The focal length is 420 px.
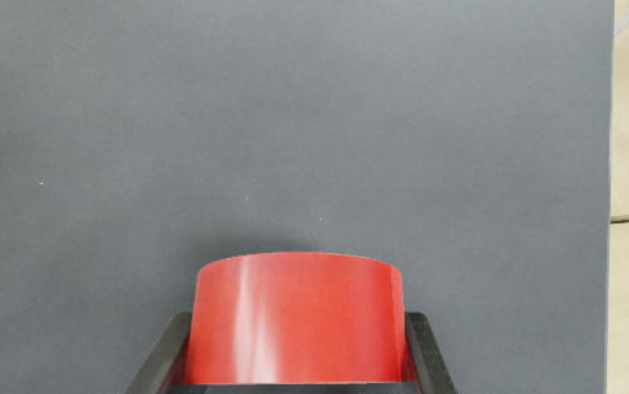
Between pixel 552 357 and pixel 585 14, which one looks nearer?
pixel 552 357

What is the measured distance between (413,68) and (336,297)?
0.426ft

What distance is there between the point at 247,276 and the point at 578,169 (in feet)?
0.46

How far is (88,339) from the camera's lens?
0.14 meters

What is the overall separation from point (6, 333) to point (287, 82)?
13.5 centimetres

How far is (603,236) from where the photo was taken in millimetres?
150

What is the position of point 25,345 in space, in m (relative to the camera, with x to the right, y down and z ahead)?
(-0.094, 0.048, 0.142)

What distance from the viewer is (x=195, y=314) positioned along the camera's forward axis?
0.312 feet

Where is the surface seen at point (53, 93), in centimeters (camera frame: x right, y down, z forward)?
(-11.1, -4.4, 18.0)

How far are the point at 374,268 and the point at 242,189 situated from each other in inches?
3.25

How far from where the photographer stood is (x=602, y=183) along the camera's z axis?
0.16m

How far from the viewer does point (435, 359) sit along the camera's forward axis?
0.09 meters

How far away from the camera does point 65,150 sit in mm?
169

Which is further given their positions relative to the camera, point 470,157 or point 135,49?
point 135,49

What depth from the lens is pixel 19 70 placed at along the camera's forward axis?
0.18m

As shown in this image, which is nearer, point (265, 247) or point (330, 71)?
point (265, 247)

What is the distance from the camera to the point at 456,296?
144 millimetres

